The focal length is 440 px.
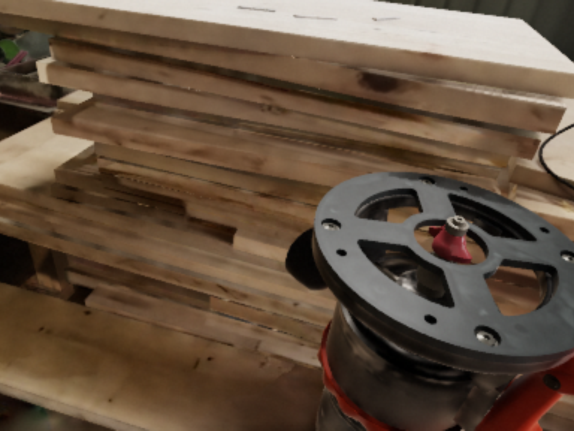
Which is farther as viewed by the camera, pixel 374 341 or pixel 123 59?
pixel 123 59

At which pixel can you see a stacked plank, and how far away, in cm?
[395,92], 33.9 cm

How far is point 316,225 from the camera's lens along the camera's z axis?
26.5 cm

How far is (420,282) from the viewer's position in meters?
0.281

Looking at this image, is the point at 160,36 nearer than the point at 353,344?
No

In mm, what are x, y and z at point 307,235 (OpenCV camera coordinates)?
(16, 17, 360)

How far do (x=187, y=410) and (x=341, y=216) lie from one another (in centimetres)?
24.9

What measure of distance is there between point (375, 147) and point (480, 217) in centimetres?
13.5

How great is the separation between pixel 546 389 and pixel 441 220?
108 millimetres

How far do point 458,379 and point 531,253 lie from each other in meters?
0.087

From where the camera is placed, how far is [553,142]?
46.1cm

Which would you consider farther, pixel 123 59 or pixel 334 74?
pixel 123 59

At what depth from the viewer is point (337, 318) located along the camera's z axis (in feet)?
0.996

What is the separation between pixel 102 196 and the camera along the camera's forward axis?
0.533 metres

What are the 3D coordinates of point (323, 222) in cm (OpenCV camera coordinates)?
(2.3, 0.4, 27.2)

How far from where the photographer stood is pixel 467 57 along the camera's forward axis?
12.90 inches

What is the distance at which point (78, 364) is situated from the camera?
42.1 centimetres

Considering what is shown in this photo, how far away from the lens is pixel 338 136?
1.380ft
